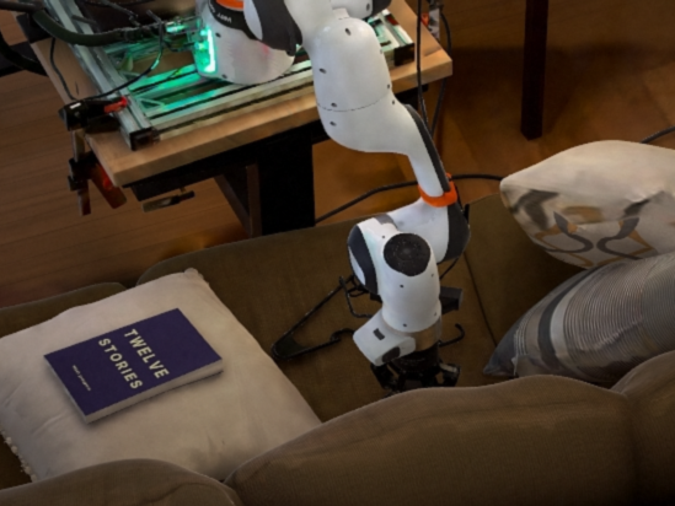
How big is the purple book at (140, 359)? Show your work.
Actual size ~ 23.0 cm
Edge pixels: (63, 390), (202, 336)
Size in the image = sqrt((202 - 63)**2 + (390 - 336)**2) = 149 px
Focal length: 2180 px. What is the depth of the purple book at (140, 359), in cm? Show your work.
Distance = focal length * actual size / size in the image = 2180 * 23.0 / 149 = 336.5 cm
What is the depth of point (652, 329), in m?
3.183
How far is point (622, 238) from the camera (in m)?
3.333
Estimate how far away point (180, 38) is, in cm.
364.4
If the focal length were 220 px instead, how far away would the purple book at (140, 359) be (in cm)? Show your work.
Distance = focal length * actual size / size in the image = 220 * 23.0 / 149 = 34.0 cm
